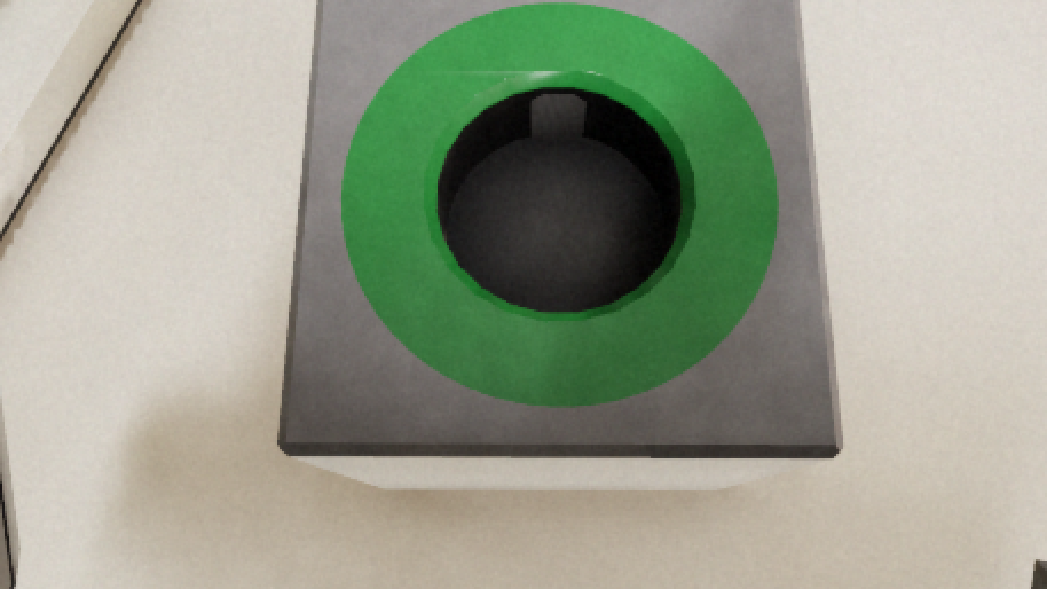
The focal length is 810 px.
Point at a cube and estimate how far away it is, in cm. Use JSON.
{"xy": [528, 280], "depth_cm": 12.1}
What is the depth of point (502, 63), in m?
0.113
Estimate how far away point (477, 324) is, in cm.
10.3
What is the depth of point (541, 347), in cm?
10.2
